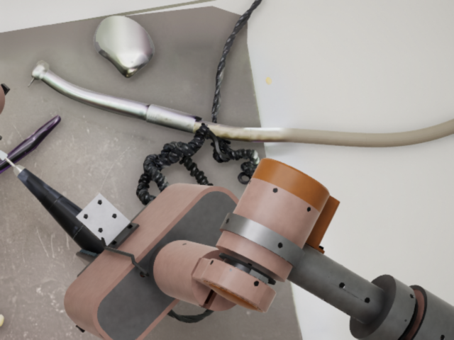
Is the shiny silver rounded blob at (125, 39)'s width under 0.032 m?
nope
